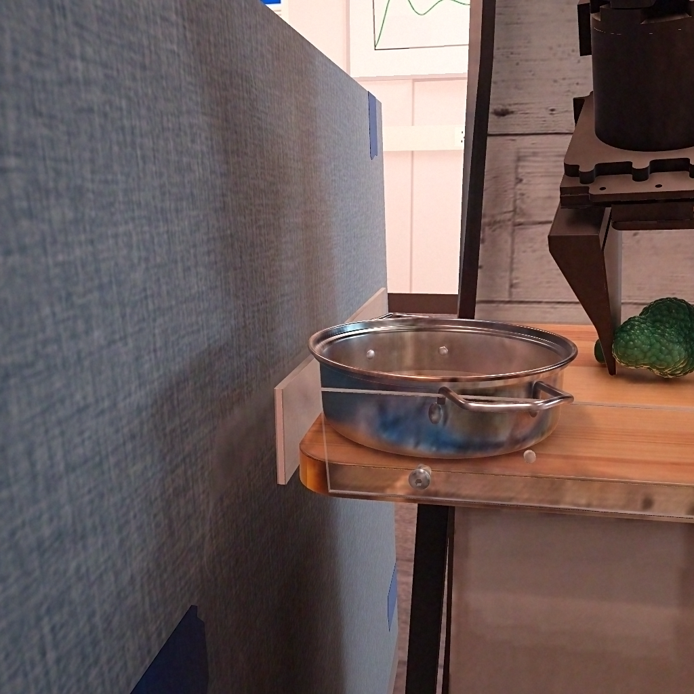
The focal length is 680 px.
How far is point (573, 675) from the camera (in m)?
0.250
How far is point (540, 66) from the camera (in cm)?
41.0
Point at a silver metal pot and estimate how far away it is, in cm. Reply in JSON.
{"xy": [421, 338], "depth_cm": 30.2}
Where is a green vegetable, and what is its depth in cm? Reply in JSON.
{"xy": [642, 345], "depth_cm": 29.9}
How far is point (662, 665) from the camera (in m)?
0.242
